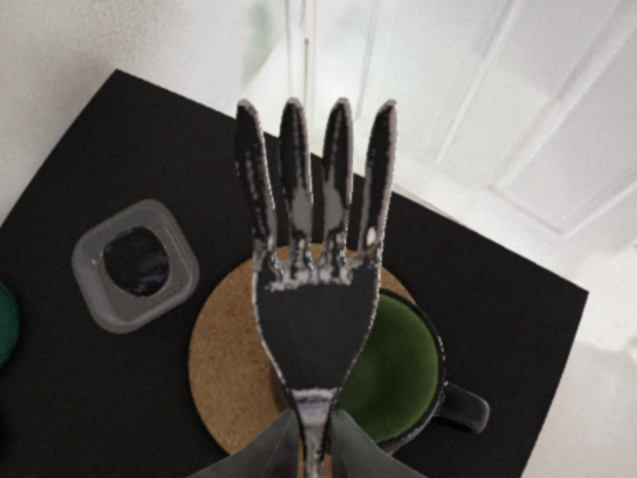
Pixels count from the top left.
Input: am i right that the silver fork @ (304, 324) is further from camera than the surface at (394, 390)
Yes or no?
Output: No
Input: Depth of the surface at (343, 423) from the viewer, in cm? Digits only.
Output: 9.1
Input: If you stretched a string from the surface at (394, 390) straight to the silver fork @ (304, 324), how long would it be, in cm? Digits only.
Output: 27.2
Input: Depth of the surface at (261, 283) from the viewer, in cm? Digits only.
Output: 8.4
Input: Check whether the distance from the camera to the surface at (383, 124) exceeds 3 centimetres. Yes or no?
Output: Yes
